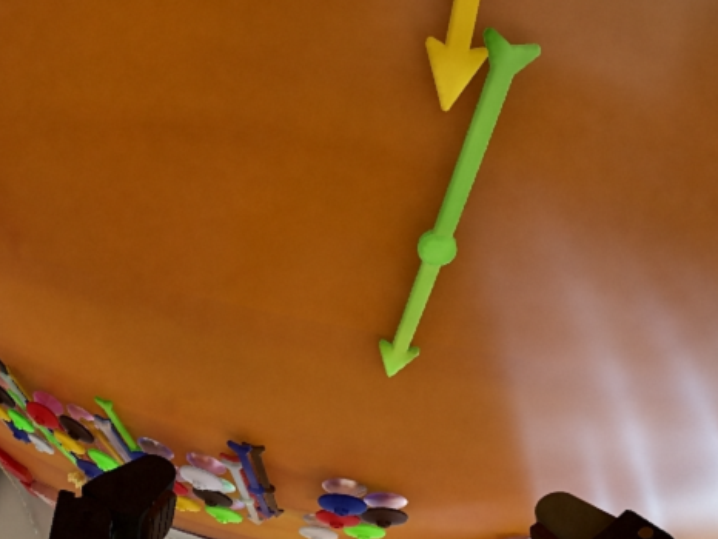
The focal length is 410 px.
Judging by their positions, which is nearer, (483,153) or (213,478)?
(483,153)

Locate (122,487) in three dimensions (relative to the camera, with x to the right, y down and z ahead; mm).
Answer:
(-58, 50, 76)

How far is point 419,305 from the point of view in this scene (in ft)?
0.339

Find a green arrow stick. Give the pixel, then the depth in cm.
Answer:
[442, 247], 9.1 cm

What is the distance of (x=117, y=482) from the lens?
77 mm

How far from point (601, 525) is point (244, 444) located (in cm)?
14.5

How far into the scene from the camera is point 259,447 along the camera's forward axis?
0.539 ft

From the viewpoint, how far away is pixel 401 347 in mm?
113

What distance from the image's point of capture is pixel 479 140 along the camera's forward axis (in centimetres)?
7.6

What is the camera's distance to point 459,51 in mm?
67

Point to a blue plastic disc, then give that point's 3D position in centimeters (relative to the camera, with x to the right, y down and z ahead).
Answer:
(338, 498), at (-1.2, 10.5, 16.7)

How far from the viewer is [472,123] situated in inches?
2.95

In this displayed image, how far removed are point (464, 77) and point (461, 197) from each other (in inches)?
1.02

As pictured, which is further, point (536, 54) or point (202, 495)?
point (202, 495)

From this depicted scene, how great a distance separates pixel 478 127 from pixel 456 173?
0.011 meters

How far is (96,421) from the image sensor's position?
163mm

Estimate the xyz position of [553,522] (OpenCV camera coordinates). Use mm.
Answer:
(51, 68, 85)

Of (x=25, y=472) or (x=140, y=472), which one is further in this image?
(x=25, y=472)
